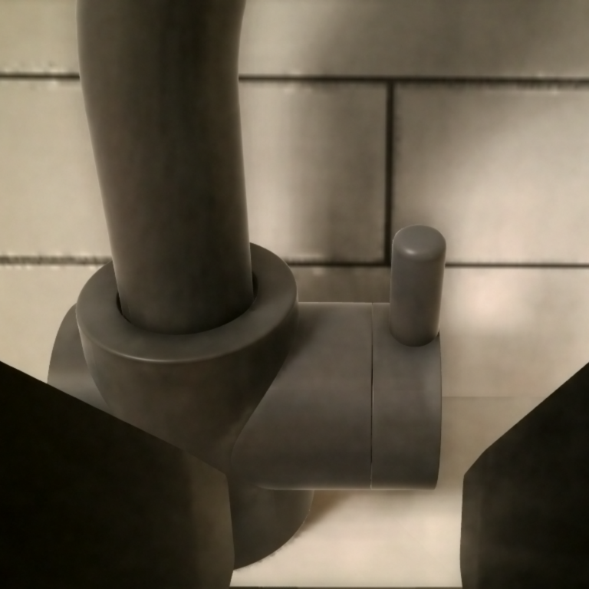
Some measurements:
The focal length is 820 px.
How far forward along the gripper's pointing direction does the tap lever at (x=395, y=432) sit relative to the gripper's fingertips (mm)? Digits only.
39
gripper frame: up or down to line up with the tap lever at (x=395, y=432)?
down
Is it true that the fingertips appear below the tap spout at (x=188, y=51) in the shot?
yes
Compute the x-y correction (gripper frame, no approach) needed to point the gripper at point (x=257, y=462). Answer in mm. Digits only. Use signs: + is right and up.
(-16, -21)
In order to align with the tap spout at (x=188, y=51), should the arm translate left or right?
left
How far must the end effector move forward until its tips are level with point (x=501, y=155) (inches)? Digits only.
3
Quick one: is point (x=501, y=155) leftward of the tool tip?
no
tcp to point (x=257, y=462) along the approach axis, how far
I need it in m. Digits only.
0.04
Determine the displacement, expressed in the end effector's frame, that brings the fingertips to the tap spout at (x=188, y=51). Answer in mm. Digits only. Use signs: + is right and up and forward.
(-19, 43, 32)
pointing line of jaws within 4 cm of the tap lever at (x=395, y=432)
yes
